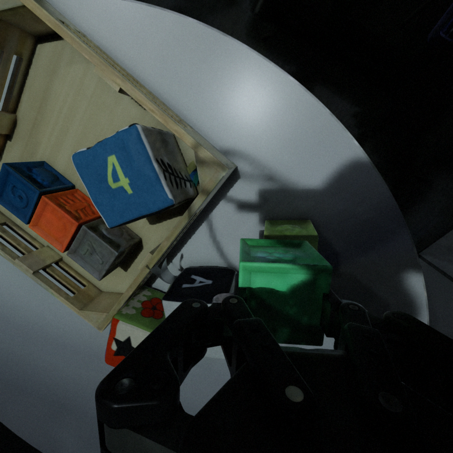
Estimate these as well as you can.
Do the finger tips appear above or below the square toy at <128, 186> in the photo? The finger tips appear below the square toy at <128, 186> in the photo.
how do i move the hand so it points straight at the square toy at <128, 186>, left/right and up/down I'd say 13.0cm to the left and 6.9cm up.
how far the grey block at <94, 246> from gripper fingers Around 23.1cm, I'd say.
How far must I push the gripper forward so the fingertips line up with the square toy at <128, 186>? 5.6cm in the pointing direction.
